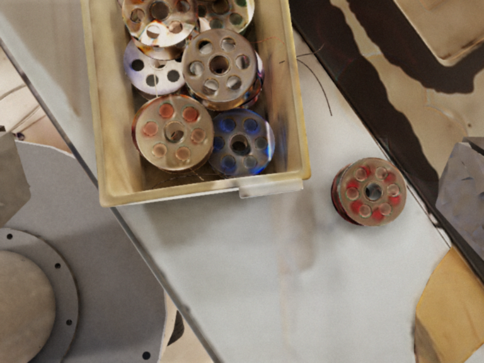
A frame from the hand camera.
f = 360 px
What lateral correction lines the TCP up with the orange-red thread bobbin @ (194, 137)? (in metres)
left 0.014 metres
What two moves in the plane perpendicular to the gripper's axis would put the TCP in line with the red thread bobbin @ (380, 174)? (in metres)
right 0.054 metres; down 0.030 metres
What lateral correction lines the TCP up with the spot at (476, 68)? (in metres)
right 0.102 metres
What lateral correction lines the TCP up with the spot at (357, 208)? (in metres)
right 0.045 metres
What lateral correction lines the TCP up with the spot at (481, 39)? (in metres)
right 0.108 metres
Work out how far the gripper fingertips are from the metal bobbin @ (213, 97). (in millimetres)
~55 millimetres
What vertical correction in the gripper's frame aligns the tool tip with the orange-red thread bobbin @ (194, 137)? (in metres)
down 0.011 metres
